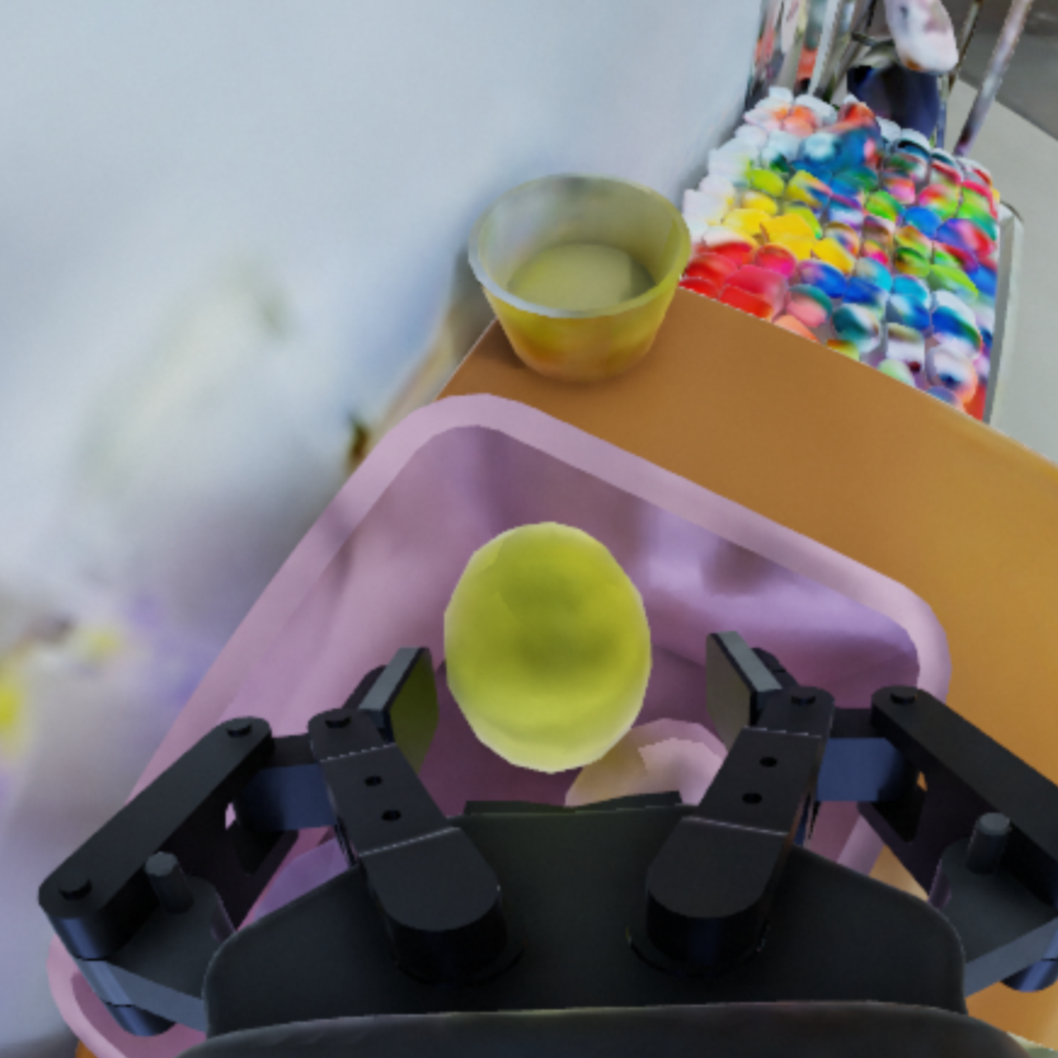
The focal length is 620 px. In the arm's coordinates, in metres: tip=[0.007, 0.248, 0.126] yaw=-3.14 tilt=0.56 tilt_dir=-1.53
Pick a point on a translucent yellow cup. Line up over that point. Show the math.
Translucent yellow cup: at (583, 302)
Spot straight below the gripper: (577, 700)
Error right in the picture ≈ 0.011 m
Error up in the picture ≈ 0.171 m
Picture right, in the arm's axes = (cos(yaw), sin(yaw)) = (cos(-3.14), sin(-3.14)) = (-1.000, -0.002)
Picture up, in the arm's axes = (-sin(yaw), cos(yaw)) = (0.002, -1.000)
Move = error right · picture right + error up · picture up = 0.011 · (-1.000, -0.002) + 0.171 · (0.002, -1.000) = (-0.011, -0.171) m
Goal = tip + move = (0.007, 0.248) + (-0.011, -0.171) = (-0.004, 0.077) m
Distance to move = √((-0.011)² + (-0.171)²) = 0.171 m
Lined up already (within 0.02 m)? 0.171 ≥ 0.02, so no
